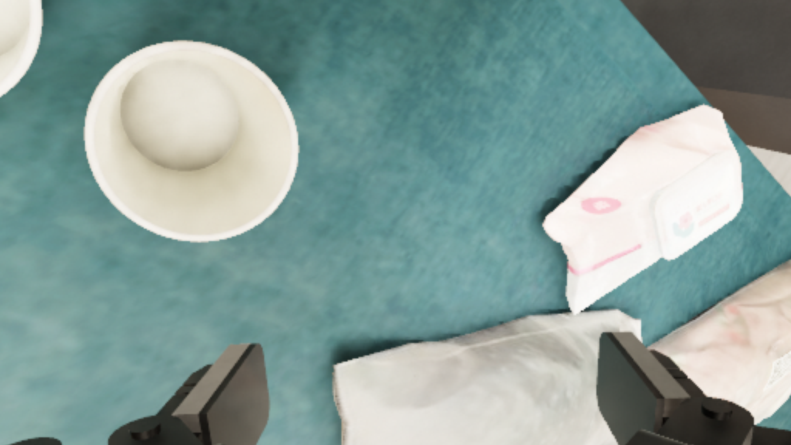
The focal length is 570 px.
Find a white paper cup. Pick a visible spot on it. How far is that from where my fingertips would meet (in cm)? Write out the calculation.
Where the fingertips would meet: pixel (432, 362), depth ≈ 15.3 cm
White paper cup: pixel (195, 121), depth ≈ 27.7 cm
Forward = object depth − fingertip depth = 27.7 − 15.3 = 12.4 cm
Right of the fingertips ≈ -11.6 cm
Down from the fingertips ≈ -9.9 cm
Total distance = √(forward² + right² + down²) = √(12.4² + (-11.6)² + (-9.9)²) = 19.7 cm
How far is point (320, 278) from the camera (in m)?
0.34
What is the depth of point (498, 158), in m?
0.37
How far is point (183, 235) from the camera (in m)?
0.22
